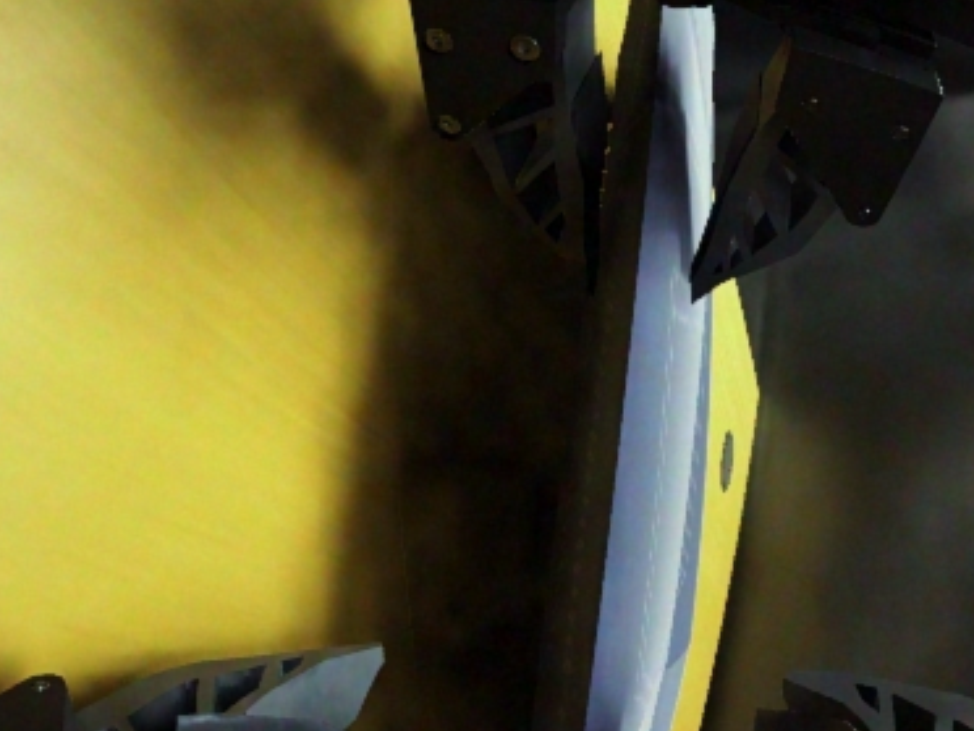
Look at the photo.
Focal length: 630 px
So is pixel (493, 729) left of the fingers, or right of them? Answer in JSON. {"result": "left"}
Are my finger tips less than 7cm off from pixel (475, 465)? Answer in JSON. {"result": false}
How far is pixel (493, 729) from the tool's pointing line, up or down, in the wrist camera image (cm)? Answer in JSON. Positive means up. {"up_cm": -6.6}
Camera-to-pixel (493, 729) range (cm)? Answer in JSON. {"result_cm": 20.9}
